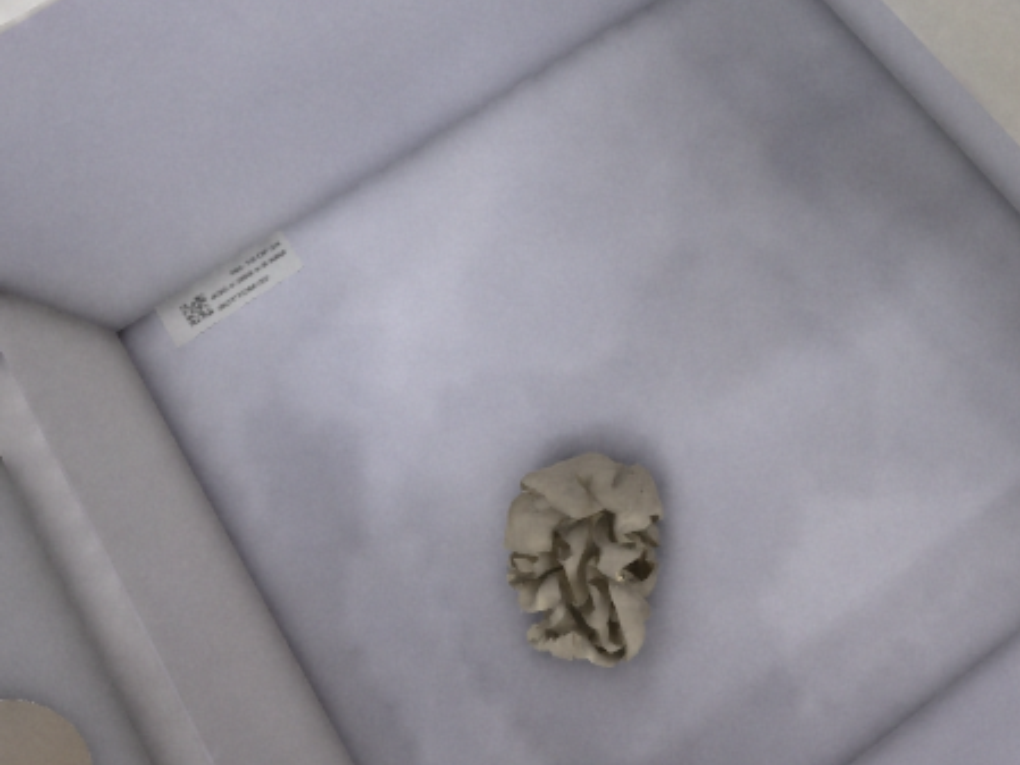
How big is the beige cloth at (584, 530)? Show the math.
True size ≈ 8.5 cm
Opposite edges: (566, 658), (595, 454)
Apparent size = √((595 - 566)² + (658 - 454)²) = 206 px
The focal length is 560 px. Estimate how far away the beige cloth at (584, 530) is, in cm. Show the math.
Distance from the camera = focal length · true size / apparent size = 560 · 8.5 / 206 = 23.1 cm
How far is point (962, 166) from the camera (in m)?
0.29
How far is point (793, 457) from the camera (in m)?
0.27
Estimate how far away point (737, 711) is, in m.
0.25
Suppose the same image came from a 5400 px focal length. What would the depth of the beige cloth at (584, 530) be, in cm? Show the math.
Distance from the camera = focal length · true size / apparent size = 5400 · 8.5 / 206 = 222.8 cm
